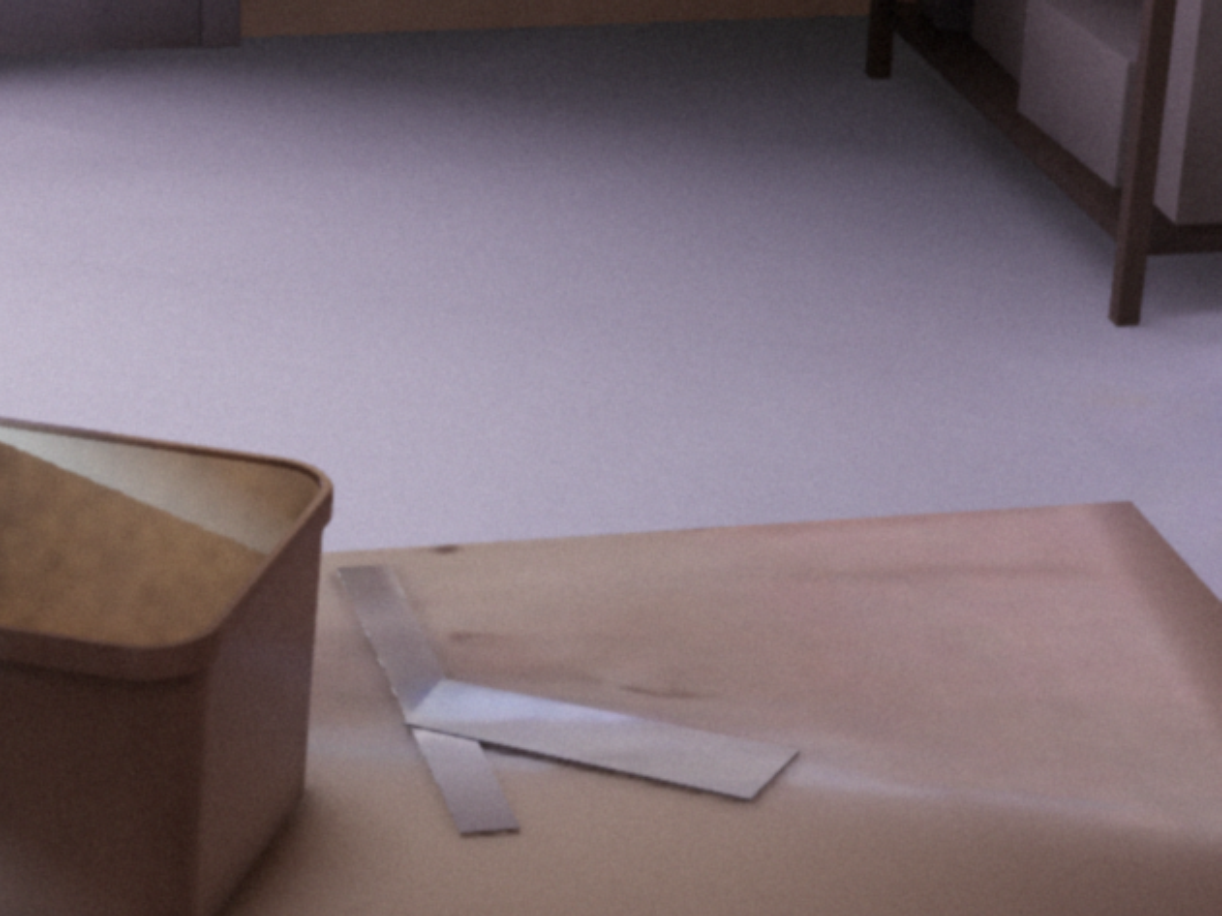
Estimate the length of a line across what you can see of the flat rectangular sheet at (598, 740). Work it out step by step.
Real size ≈ 19.3 cm
Edges: (420, 704), (776, 776)
Size in the image = sqrt((776 - 420)^2 + (776 - 704)^2) = 363 px
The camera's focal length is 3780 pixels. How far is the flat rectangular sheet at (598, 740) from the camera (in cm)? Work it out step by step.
Depth = focal length * real size / size in the image = 3780 * 19.3 / 363 = 201.0 cm
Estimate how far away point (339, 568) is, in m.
2.130
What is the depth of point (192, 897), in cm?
174.4
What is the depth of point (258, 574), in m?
1.732
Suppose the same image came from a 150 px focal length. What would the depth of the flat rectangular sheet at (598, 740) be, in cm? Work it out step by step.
Depth = focal length * real size / size in the image = 150 * 19.3 / 363 = 8.0 cm
